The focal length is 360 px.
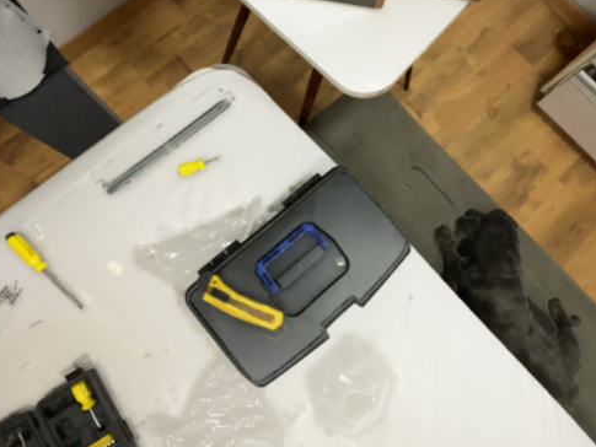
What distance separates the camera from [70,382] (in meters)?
0.641

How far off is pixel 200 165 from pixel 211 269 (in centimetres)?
23.3

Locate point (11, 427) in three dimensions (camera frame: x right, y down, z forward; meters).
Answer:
(-0.504, 0.361, 0.640)

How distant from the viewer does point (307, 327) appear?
0.566 meters

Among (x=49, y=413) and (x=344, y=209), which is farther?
(x=49, y=413)

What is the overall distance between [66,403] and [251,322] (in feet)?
1.308

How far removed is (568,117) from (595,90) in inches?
6.09

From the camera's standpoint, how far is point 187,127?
74.3 cm

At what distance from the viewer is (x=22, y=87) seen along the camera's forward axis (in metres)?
0.634

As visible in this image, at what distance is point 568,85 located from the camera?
4.241 feet

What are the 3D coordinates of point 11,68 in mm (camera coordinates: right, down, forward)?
(-477, -259, 602)

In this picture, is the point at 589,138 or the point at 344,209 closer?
the point at 344,209

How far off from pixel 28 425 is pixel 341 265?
0.608 meters

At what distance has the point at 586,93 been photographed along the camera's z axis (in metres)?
1.262

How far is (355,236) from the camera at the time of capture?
593mm

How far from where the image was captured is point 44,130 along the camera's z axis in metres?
0.741

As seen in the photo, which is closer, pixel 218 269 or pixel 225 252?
pixel 218 269
